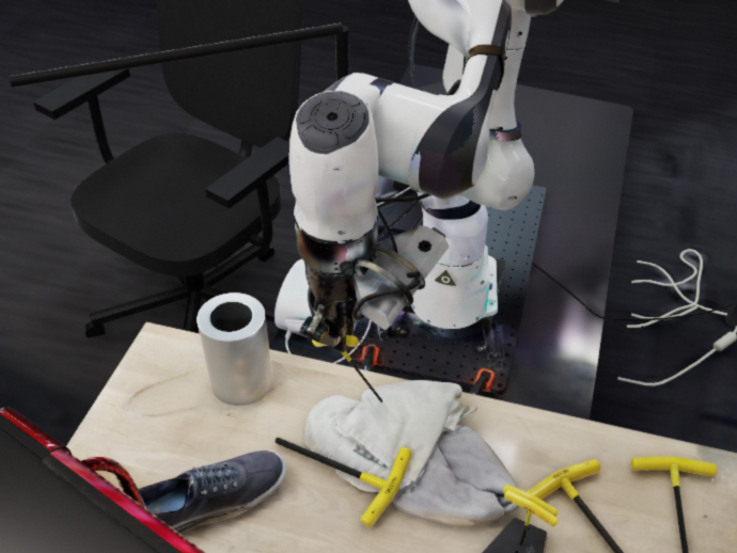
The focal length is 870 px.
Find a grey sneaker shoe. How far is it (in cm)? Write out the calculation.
Location: (190, 494)
Edges: (208, 464), (225, 519)
Span in pixels = √((225 - 208)² + (519 - 464)²) = 58 px
True span ≈ 8.2 cm
Depth = focal length × true span / span in pixels = 870 × 8.2 / 58 = 123.0 cm
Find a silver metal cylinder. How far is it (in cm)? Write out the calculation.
Location: (244, 365)
Edges: (227, 293), (245, 404)
Span in pixels = √((245 - 227)² + (404 - 293)²) = 112 px
True span ≈ 18.0 cm
Depth = focal length × true span / span in pixels = 870 × 18.0 / 112 = 139.8 cm
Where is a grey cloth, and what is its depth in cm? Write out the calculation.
Location: (464, 463)
Edges: (426, 462), (499, 517)
Span in pixels = √((499 - 426)² + (517 - 462)²) = 91 px
True span ≈ 13.6 cm
Depth = focal length × true span / span in pixels = 870 × 13.6 / 91 = 130.0 cm
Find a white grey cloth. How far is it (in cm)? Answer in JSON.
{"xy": [350, 441], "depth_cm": 130.8}
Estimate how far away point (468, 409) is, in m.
1.36
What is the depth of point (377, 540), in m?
1.24
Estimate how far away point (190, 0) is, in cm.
222.0
